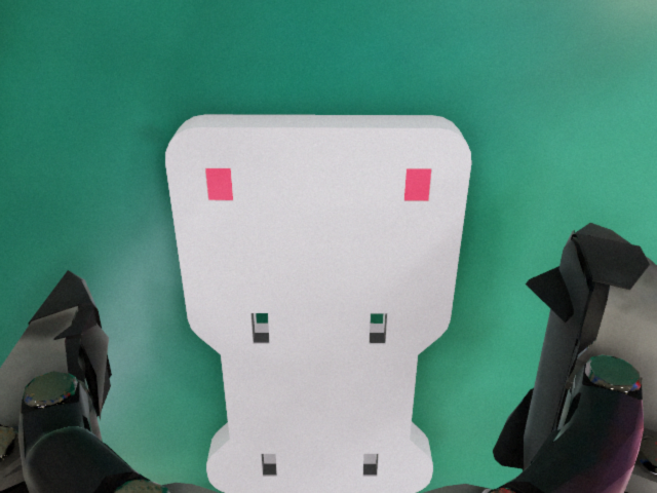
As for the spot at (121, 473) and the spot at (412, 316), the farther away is the spot at (412, 316).
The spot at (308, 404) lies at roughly 17.8 cm from the camera.
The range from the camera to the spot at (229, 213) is 14.7 cm.
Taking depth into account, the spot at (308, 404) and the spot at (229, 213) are 6.5 cm apart.
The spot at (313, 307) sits 16.1 cm from the camera.
